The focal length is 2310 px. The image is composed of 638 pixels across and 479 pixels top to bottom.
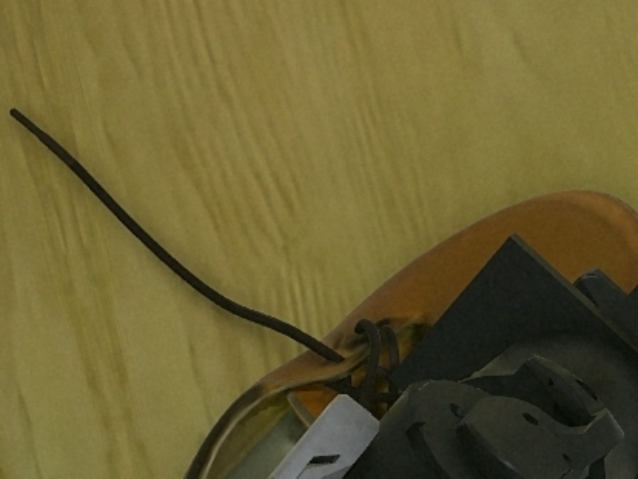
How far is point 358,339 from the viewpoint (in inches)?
36.99

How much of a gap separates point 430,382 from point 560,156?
413 millimetres

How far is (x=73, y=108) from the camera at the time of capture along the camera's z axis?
106.1 centimetres

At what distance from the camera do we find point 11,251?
104.7 cm

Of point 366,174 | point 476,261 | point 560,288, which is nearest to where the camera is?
point 560,288

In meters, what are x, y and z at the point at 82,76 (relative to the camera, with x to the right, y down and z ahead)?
(-0.109, -0.075, 1.064)

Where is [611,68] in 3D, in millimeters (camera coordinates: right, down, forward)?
(129, -76, 1028)

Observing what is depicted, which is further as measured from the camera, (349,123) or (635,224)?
(349,123)

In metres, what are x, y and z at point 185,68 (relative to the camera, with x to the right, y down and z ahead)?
(-0.061, -0.078, 1.058)

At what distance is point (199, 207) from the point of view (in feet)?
3.411

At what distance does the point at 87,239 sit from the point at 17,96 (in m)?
0.078

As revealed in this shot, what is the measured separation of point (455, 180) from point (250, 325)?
0.111 meters

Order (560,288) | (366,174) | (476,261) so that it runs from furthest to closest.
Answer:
(366,174)
(476,261)
(560,288)

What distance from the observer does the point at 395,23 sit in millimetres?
1048

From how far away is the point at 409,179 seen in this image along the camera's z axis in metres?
1.029

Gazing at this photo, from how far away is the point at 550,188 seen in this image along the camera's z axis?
101.8 centimetres

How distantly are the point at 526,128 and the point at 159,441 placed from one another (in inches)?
8.38

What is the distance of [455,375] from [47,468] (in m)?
0.324

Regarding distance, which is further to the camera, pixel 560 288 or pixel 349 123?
pixel 349 123

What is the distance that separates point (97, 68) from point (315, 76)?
0.101 metres

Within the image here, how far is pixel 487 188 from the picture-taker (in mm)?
1023

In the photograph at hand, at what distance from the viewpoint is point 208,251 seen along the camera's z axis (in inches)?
40.70
